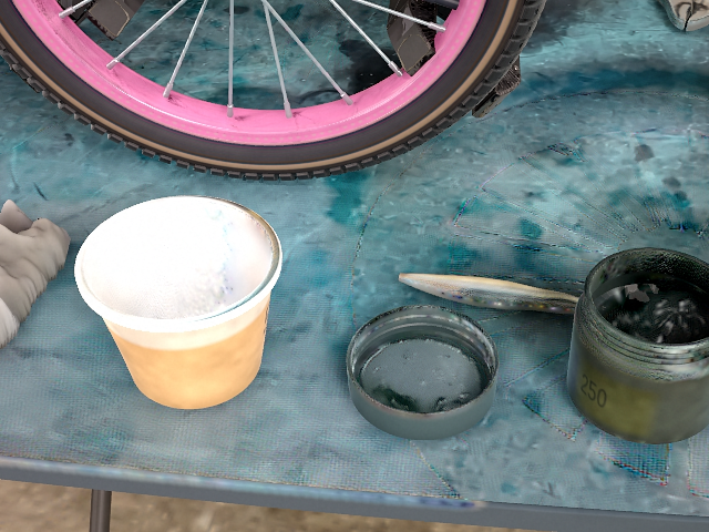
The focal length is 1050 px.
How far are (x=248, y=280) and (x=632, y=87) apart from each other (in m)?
0.404

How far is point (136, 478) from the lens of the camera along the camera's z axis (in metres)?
0.595

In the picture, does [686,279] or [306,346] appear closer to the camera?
[686,279]

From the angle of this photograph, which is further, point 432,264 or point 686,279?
point 432,264

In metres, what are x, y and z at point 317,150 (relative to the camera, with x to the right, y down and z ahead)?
(-0.027, -0.084, 0.763)

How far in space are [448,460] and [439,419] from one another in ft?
0.080

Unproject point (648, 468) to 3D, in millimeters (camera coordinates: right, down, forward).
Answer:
(165, 113, 588)

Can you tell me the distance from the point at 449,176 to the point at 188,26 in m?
0.326

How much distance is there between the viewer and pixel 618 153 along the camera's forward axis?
812mm

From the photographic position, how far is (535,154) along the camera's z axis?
0.817 meters

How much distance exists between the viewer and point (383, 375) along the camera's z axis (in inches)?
25.33

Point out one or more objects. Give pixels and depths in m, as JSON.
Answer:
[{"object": "pink rimmed bicycle wheel", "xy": [42, 26], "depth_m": 0.708}, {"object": "beige toothbrush", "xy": [468, 288], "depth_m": 0.683}, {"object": "dark jar lid", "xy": [440, 362], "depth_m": 0.650}, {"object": "plastic tub", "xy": [152, 263], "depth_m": 0.657}]

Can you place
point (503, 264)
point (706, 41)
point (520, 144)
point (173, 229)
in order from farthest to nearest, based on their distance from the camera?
point (706, 41)
point (520, 144)
point (503, 264)
point (173, 229)

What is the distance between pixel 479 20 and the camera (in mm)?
678

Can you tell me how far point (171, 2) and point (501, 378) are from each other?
0.555 m

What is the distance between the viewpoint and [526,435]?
2.000ft

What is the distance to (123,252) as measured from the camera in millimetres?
638

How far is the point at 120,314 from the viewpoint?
565mm
